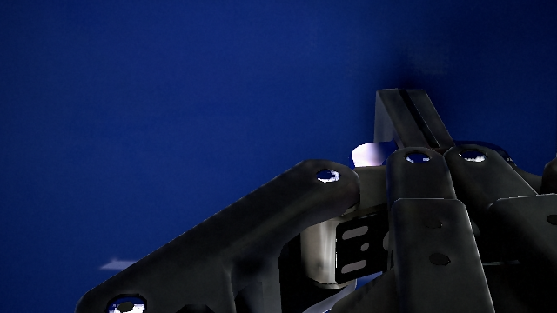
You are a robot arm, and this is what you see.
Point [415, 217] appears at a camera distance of 0.100m.
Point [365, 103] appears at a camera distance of 0.177m.
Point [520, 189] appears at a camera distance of 0.115m.
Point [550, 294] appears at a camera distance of 0.090m.
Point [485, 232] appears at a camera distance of 0.110m.
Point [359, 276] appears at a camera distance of 0.126m.
